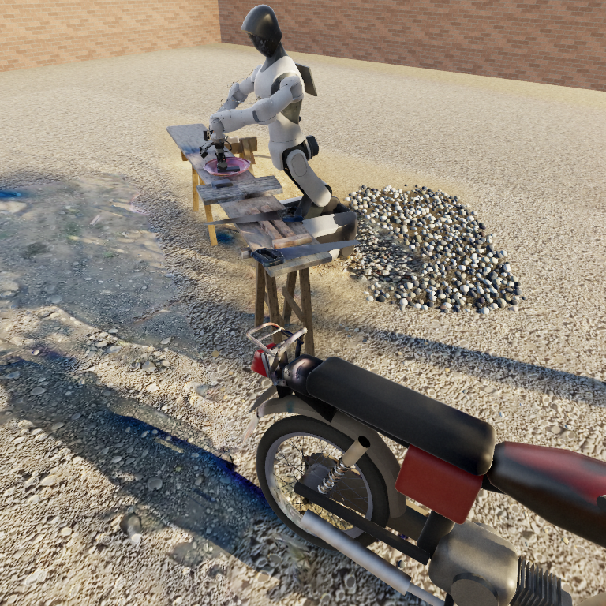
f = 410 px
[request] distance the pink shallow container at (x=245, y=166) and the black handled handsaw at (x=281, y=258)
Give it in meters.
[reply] around 1.16m
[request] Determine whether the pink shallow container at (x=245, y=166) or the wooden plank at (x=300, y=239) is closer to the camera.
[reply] the wooden plank
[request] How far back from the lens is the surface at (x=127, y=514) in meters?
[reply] around 1.74m
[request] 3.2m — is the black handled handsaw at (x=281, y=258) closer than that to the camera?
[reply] yes
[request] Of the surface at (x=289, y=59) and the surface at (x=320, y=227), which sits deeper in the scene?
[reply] the surface at (x=320, y=227)
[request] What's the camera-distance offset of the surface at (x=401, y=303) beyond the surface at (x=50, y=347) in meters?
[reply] around 0.39m
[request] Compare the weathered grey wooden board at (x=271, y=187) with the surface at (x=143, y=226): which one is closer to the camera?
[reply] the weathered grey wooden board at (x=271, y=187)
